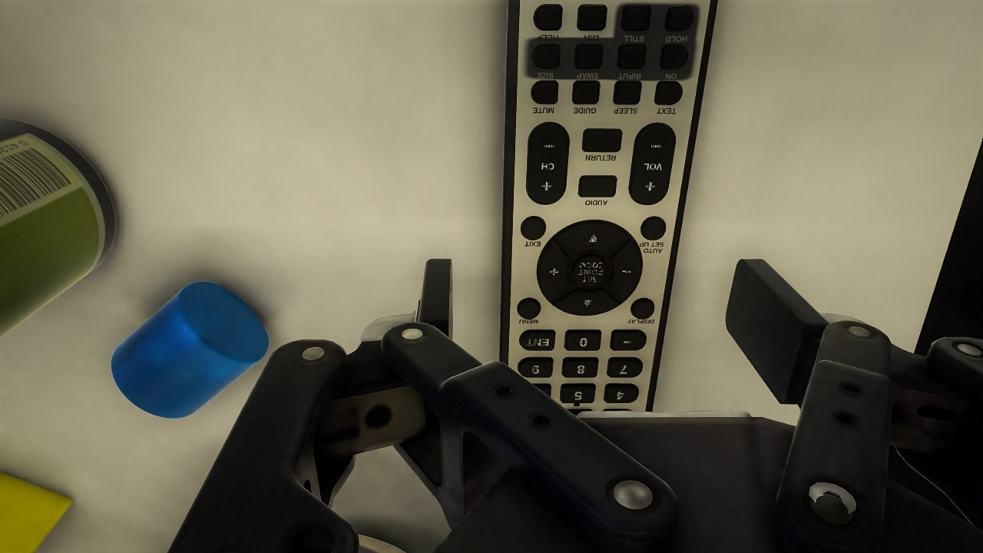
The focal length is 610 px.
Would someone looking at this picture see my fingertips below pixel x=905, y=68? Yes.
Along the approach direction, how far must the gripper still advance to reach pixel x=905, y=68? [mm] Close to 20 millimetres.
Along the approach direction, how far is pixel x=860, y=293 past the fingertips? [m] About 0.020 metres, forward only.
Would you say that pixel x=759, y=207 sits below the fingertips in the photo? No.
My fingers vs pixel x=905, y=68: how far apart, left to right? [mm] Something like 90 millimetres to the right.
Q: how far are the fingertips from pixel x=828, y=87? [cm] That's about 8.7 centimetres.
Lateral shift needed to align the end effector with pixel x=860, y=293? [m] About 0.097 metres to the right.
